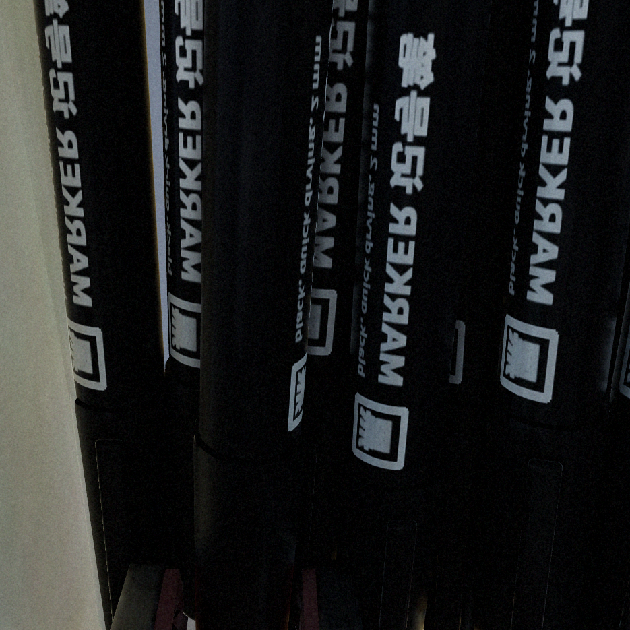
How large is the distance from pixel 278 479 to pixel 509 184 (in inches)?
1.88

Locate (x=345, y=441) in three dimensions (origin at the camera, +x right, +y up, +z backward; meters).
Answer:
(0.004, -0.018, -0.104)

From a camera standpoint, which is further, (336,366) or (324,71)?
(336,366)

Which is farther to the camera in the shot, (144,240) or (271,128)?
(144,240)

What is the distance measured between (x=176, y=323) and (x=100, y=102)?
0.102 feet

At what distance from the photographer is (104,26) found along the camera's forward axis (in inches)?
3.27

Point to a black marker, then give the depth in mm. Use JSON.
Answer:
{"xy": [266, 202], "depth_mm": 77}

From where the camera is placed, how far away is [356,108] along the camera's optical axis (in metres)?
0.09

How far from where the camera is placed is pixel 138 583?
104 mm

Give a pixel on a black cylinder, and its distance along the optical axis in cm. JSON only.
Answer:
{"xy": [244, 585], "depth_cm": 9.9}

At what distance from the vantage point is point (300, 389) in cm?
9.2

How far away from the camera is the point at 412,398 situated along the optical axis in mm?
94

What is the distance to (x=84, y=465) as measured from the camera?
108 mm

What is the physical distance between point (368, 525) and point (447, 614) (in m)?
0.03

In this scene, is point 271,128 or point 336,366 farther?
point 336,366

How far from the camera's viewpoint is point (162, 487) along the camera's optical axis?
0.367 feet

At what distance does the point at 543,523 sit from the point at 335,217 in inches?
1.86

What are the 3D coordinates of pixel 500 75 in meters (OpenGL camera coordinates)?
(0.022, 0.029, -0.087)

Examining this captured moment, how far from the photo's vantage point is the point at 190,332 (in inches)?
3.89
